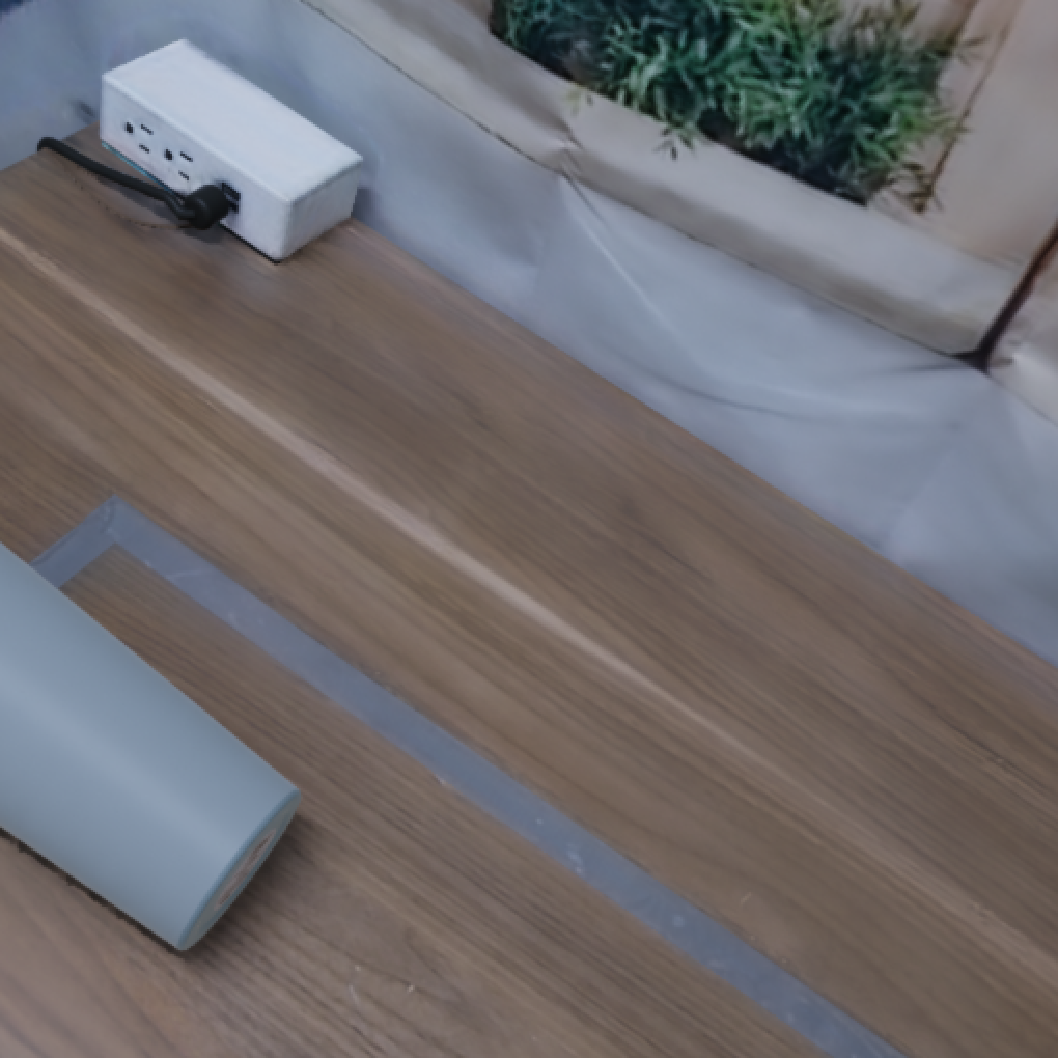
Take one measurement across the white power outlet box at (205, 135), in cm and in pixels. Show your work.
Physical size ≈ 15.4 cm
Edge pixels: (108, 70), (338, 223)
Size in the image = √((338 - 108)² + (223 - 70)²) = 276 px
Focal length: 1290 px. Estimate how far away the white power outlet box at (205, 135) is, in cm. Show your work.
Depth = focal length × physical size / size in the image = 1290 × 15.4 / 276 = 72.0 cm
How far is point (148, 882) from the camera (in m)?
0.452
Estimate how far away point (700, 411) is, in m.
0.727
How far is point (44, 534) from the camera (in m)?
0.595
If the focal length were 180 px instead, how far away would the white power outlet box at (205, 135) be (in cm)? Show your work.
Depth = focal length × physical size / size in the image = 180 × 15.4 / 276 = 10.0 cm
